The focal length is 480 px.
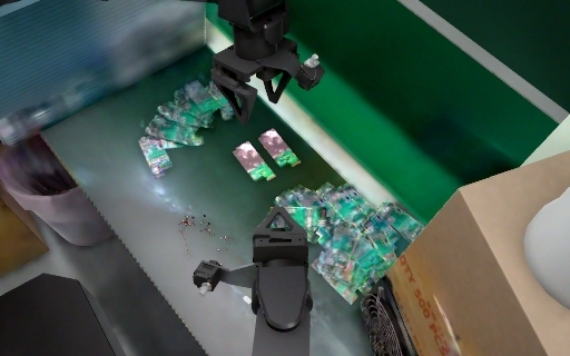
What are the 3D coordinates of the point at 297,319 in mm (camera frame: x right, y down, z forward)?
(13, 147, 492)

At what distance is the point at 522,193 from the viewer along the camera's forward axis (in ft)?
1.427

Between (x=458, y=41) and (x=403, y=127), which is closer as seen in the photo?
(x=403, y=127)

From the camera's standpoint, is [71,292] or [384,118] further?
[71,292]

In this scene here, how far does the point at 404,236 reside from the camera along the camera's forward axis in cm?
84.5

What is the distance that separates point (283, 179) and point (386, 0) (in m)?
0.571

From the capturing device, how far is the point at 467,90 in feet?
3.391

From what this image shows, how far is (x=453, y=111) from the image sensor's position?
3.284 feet

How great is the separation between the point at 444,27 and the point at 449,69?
0.128 metres

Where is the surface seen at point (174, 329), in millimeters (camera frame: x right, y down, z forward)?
(-320, 439, 1375)

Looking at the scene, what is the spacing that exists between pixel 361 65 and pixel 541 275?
0.736 meters

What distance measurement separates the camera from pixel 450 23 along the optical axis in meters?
1.127

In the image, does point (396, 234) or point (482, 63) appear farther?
point (482, 63)

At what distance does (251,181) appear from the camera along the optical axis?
2.862 ft

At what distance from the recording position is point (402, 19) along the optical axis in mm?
1127

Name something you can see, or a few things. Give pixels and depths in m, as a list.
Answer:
- piled circuit board [372, 256]: 0.803 m

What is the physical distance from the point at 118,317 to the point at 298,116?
33.40 inches

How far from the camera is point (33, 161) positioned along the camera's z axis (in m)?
1.308
